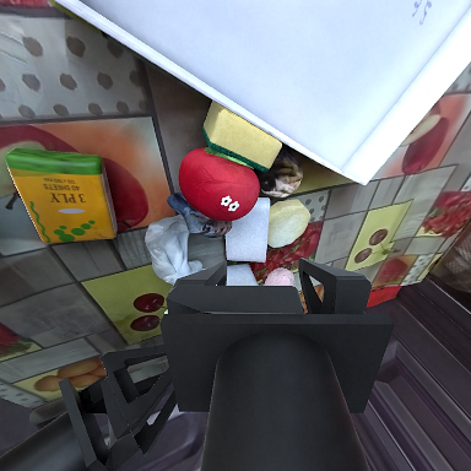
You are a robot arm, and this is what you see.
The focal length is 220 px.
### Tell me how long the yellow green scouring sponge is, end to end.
6.6 centimeters

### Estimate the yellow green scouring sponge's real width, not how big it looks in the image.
2.8 centimeters

